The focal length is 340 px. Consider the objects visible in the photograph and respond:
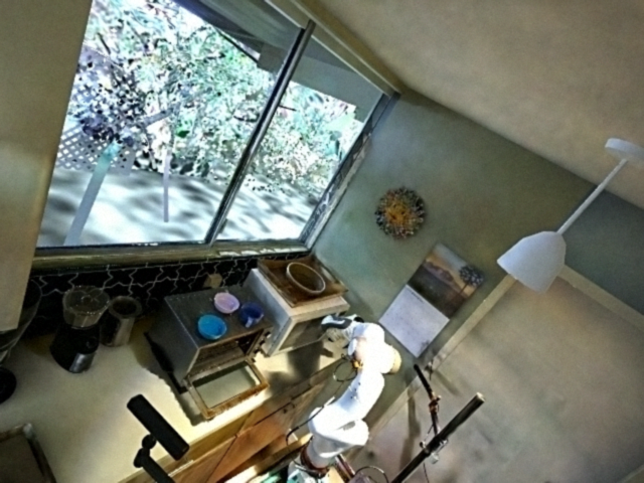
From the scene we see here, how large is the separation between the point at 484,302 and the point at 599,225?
23.48 inches

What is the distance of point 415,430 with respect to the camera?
201.7 cm

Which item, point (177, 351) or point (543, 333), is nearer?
point (177, 351)

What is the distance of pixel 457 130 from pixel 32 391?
2.133 m

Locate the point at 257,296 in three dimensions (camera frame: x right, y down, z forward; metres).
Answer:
(-0.352, 0.297, 1.852)

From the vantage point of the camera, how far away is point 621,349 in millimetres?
1470

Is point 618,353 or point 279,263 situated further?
point 279,263

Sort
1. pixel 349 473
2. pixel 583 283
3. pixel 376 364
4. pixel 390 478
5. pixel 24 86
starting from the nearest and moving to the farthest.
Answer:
pixel 24 86
pixel 376 364
pixel 583 283
pixel 349 473
pixel 390 478

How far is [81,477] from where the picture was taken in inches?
40.62

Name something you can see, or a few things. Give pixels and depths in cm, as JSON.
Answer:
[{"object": "hanging wall calendar", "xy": [425, 304], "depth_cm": 193.6}, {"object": "wicker basket", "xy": [304, 282], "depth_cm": 202.5}, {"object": "coffee grinder", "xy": [81, 301], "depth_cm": 122.7}, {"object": "blue round container", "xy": [251, 311], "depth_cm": 163.0}]

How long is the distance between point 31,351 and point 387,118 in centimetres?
202.3

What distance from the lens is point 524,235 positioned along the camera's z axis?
165.6cm

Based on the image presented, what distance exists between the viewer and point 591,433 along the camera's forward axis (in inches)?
60.50

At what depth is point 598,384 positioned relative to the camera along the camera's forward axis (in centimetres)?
151.8

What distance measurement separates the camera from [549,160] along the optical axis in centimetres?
157.7

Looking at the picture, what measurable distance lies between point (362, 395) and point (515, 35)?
45.39 inches

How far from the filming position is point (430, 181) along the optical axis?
191.6cm

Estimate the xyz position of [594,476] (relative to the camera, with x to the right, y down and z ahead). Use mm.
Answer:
(1222, 1055, 1534)
